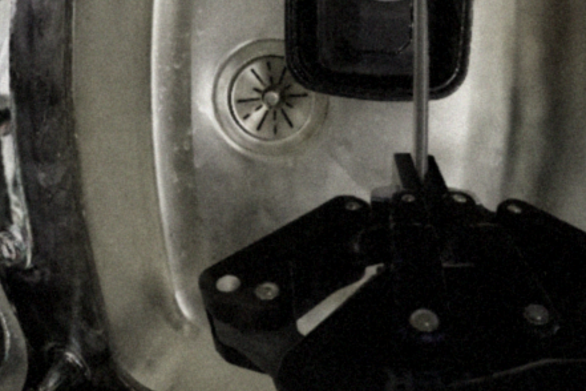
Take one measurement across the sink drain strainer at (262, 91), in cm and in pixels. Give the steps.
Physical size ≈ 8.2 cm
Edges: (243, 69), (295, 131)
Apparent size = √((295 − 243)² + (131 − 69)²) = 81 px
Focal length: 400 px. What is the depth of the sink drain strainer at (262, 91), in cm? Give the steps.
Distance = focal length × physical size ÷ apparent size = 400 × 8.2 ÷ 81 = 40.5 cm
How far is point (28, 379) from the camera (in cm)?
29.2
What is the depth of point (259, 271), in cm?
9.3
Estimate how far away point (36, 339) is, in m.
0.300
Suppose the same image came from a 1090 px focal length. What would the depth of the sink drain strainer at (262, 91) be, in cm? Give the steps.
Distance = focal length × physical size ÷ apparent size = 1090 × 8.2 ÷ 81 = 110.3 cm
